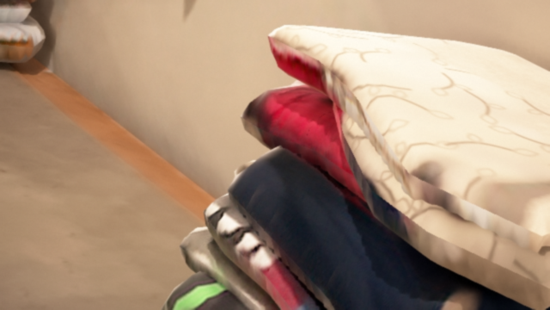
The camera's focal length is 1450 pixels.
Operator: Camera-to-folded cream garment @ (457, 182) range? A rough figure will do. Reply in plain English.
Robot: Seen from the camera, the folded cream garment @ (457, 182) lies at a depth of 52cm.
Operator: What's the camera's distance to the point at (297, 216)? A rough figure will do. Reply in plain English.
Robot: In this image, the depth of the point at (297, 216) is roughly 62cm.
Operator: The point at (307, 279) vs the point at (207, 146), which is nearer the lens? Reply in plain English.
Robot: Depth-wise, of the point at (307, 279) and the point at (207, 146), the nearer is the point at (307, 279).
Operator: Looking at this photo, would you say the point at (452, 222) is nearer to the camera than the point at (119, 99)? Write 1 for yes and 0 for no.
Robot: 1
